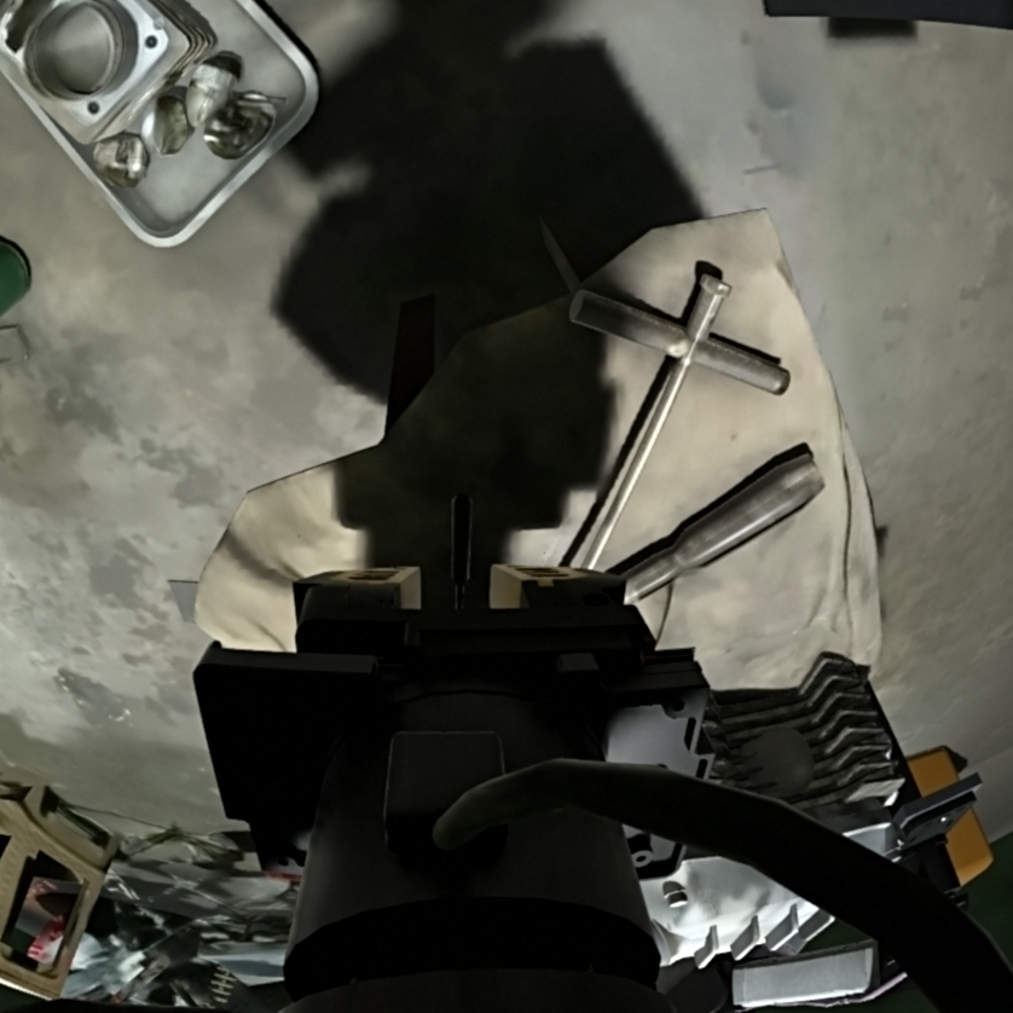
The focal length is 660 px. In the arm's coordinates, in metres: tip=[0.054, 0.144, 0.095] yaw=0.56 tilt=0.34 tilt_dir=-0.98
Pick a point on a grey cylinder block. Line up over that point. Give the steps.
Grey cylinder block: pixel (116, 64)
Spot straight below the gripper: (455, 541)
Error right in the picture ≈ -0.219 m
Error up in the picture ≈ 0.172 m
Picture right, in the arm's axes = (cos(yaw), sin(yaw)) = (cos(0.56), sin(0.56)) = (0.847, 0.531)
Picture up, in the arm's axes = (-sin(yaw), cos(yaw)) = (-0.531, 0.847)
Move = error right · picture right + error up · picture up = -0.219 · (0.847, 0.531) + 0.172 · (-0.531, 0.847) = (-0.277, 0.029) m
Target = tip + move = (0.054, 0.144) + (-0.277, 0.029) = (-0.223, 0.173) m
Length of the move = √((-0.277)² + 0.029²) = 0.279 m
Lined up before moving (within 0.02 m)? 0.279 ≥ 0.02, so no
